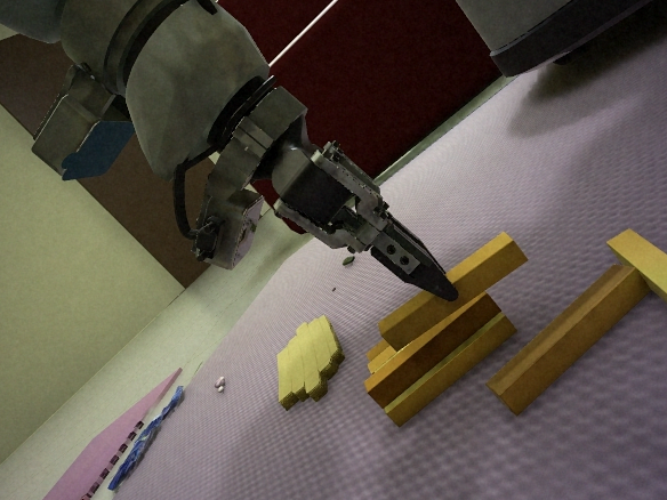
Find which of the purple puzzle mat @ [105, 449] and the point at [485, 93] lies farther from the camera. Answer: point at [485, 93]
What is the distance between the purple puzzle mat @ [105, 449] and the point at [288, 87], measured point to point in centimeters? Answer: 90.3
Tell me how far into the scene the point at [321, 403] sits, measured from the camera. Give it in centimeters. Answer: 40.4
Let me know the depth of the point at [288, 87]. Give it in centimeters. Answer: 112.0
